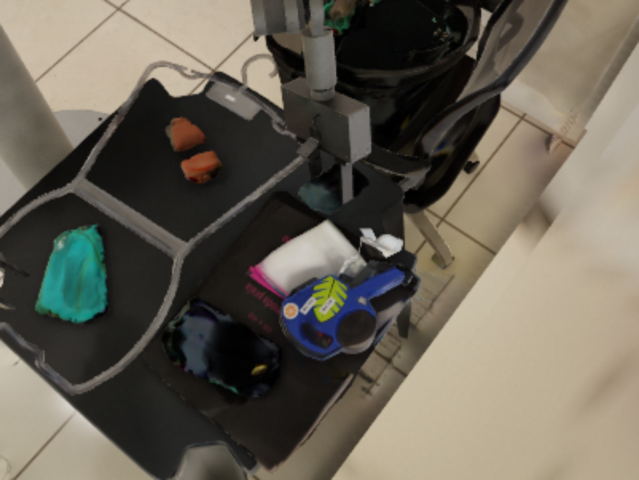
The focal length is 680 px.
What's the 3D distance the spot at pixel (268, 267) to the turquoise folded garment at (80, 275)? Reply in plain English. The spot at pixel (268, 267) and the turquoise folded garment at (80, 275) sit about 338mm from each other.
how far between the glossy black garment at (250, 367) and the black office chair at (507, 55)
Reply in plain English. As the crow flies, the glossy black garment at (250, 367) to the black office chair at (507, 55) is 718mm.
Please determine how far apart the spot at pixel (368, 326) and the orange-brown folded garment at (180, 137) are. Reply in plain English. A straight line from the spot at pixel (368, 326) to the orange-brown folded garment at (180, 137) would be 520mm long.
